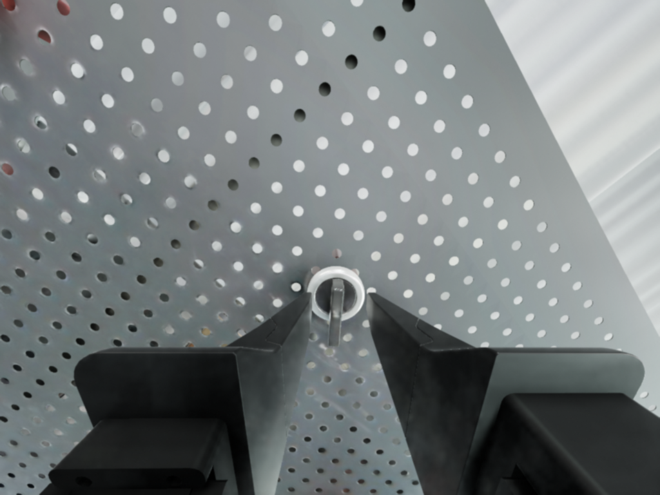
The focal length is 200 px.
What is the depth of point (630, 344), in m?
0.13
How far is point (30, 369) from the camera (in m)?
0.13
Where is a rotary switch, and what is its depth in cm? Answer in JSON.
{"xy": [338, 302], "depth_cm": 9.9}
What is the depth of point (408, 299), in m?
0.12
